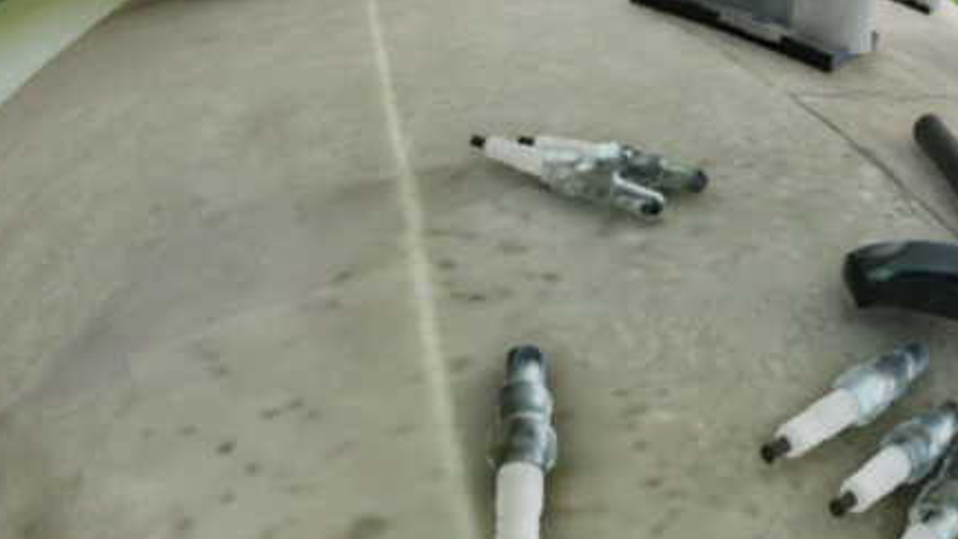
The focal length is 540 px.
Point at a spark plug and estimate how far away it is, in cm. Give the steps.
Position in the image: (524, 395)
Endpoints: (490, 465), (554, 465)
Apparent span = 554 - 490 = 64 px
Real span ≈ 1.6 cm
Distance from the camera = focal length · real span / apparent span = 540 · 1.6 / 64 = 13.5 cm
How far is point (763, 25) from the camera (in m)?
0.370
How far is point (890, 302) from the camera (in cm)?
16.2
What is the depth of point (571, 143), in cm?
22.9
